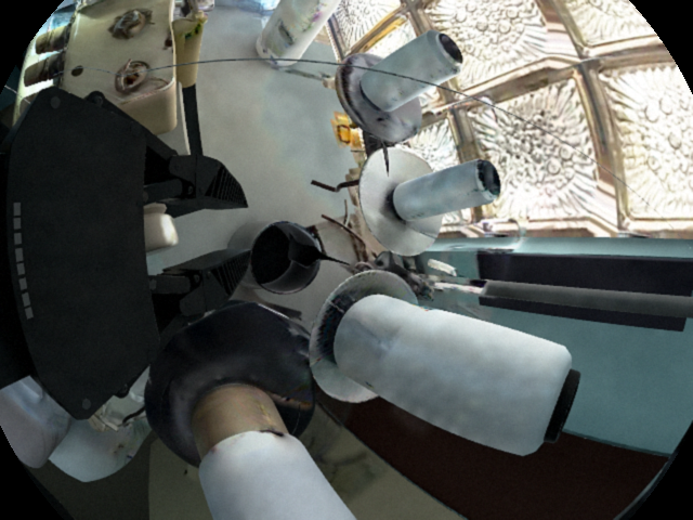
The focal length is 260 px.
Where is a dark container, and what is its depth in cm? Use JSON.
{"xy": [284, 255], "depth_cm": 33.5}
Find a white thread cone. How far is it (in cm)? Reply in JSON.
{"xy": [419, 197], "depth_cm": 22.7}
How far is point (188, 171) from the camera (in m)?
0.103
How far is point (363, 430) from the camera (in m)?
0.471
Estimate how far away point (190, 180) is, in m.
0.105
